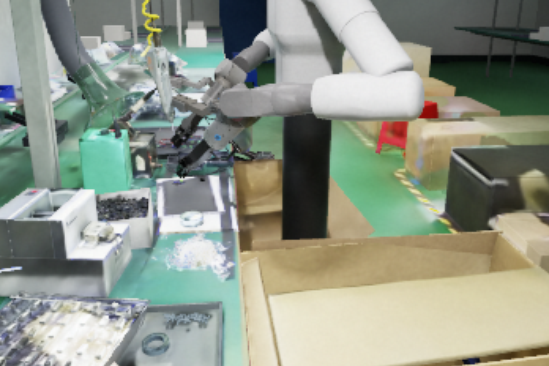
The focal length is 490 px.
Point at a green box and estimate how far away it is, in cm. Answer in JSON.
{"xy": [114, 147], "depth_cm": 120.4}
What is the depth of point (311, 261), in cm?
102.4
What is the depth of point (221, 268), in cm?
90.7
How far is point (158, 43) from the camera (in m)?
1.106
